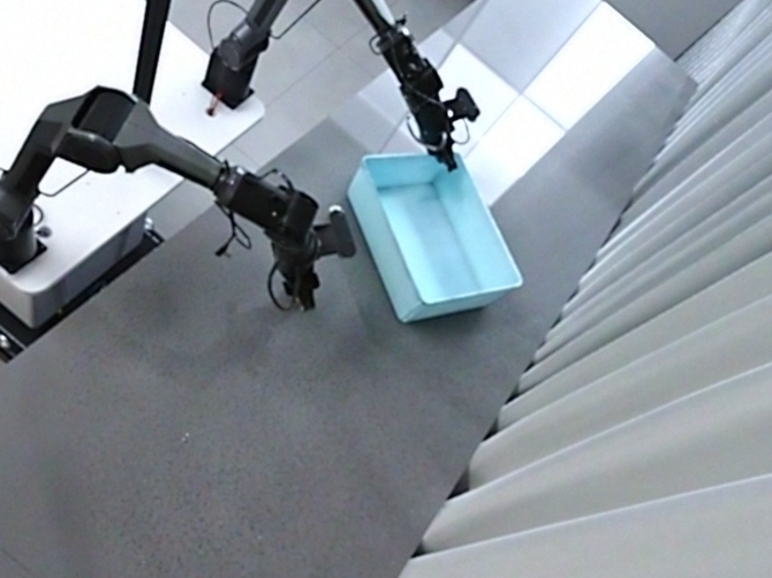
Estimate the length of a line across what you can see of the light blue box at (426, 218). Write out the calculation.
True size: about 33.3 cm
Endpoints: (400, 154), (464, 309)
Size in pixels = sqrt((464 - 400)^2 + (309 - 154)^2) = 168 px
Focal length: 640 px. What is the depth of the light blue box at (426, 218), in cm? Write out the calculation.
Distance = focal length * true size / size in pixels = 640 * 33.3 / 168 = 126.9 cm
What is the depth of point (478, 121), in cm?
154.0
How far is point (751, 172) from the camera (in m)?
1.003
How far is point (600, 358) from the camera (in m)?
0.988
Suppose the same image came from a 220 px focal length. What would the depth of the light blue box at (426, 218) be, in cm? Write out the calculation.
Distance = focal length * true size / size in pixels = 220 * 33.3 / 168 = 43.6 cm
